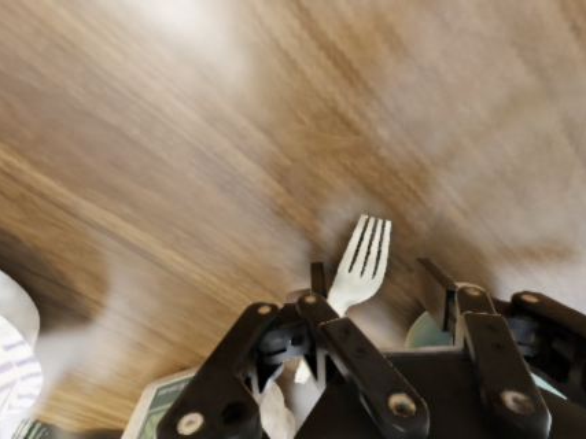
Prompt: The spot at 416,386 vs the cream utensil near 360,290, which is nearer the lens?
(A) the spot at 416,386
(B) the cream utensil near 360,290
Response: A

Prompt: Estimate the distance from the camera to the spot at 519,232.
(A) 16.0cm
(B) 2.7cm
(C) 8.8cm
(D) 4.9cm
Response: A

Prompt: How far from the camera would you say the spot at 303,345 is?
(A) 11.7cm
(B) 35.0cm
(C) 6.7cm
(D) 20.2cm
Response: A

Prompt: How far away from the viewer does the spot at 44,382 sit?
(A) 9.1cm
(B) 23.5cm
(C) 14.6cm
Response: B

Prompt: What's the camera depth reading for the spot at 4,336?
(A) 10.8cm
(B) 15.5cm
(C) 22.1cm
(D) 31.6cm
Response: B

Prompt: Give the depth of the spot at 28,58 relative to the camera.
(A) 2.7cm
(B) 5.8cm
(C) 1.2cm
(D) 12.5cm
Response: D

